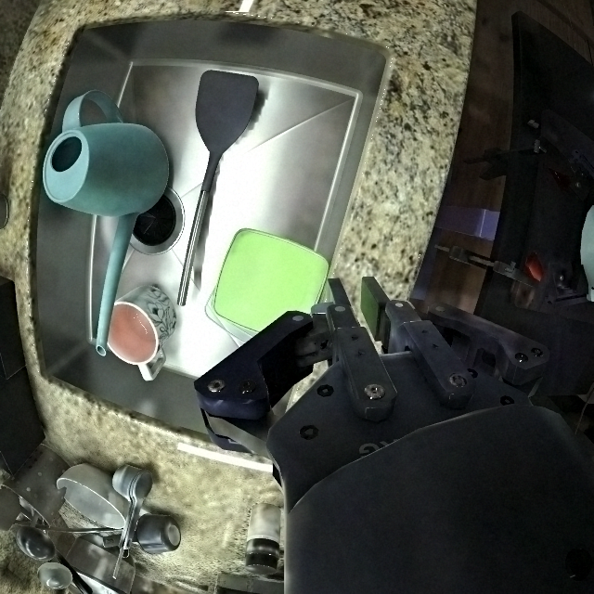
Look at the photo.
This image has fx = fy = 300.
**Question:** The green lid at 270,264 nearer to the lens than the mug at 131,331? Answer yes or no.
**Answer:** Yes

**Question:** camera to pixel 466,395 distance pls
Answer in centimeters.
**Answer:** Approximately 7.0 centimeters

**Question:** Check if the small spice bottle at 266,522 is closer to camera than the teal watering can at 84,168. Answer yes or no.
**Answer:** No

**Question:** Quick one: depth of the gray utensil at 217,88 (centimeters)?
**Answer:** Approximately 34.3 centimeters

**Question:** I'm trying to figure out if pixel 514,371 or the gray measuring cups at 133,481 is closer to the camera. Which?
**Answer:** Pixel 514,371

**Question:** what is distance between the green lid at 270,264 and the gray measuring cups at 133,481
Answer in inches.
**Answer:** Approximately 14.8 inches

